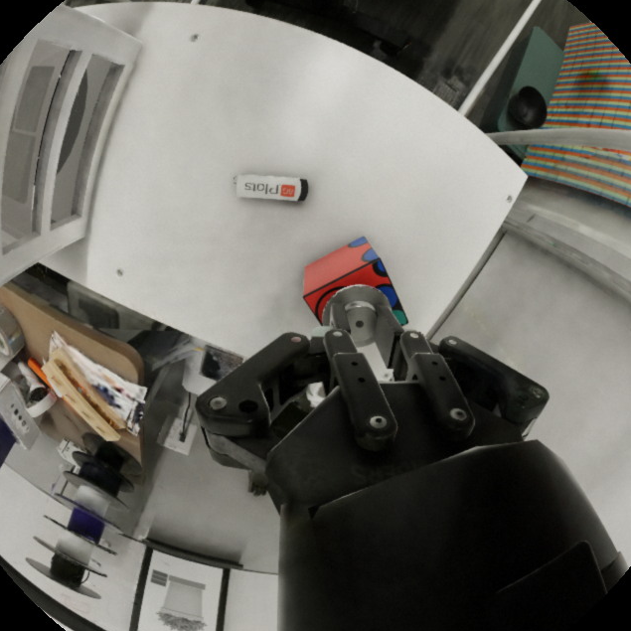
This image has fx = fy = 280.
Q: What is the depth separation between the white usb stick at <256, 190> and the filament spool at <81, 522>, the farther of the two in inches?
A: roughly 6.2 inches
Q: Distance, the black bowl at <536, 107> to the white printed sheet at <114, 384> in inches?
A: roughly 55.6 inches
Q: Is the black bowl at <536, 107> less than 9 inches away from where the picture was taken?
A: nope
